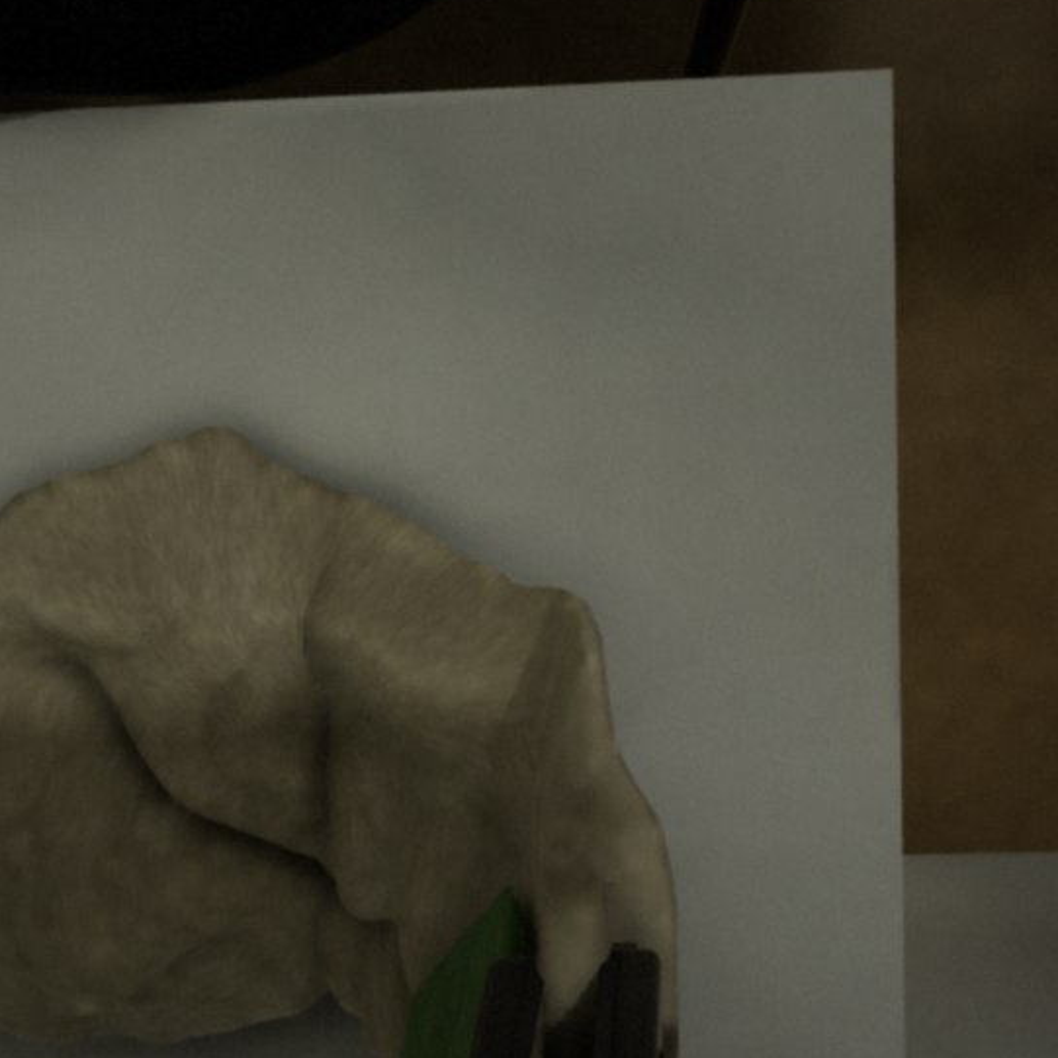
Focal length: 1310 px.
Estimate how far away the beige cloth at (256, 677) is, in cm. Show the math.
Actual size ≈ 10.9 cm
Opposite edges: (233, 1030), (271, 461)
Size in pixels = √((271 − 233)² + (1030 − 461)²) = 570 px
Depth = focal length × actual size ÷ size in pixels = 1310 × 10.9 ÷ 570 = 25.1 cm
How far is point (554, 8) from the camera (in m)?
0.907
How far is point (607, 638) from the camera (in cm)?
25.9
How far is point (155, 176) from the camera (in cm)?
24.2
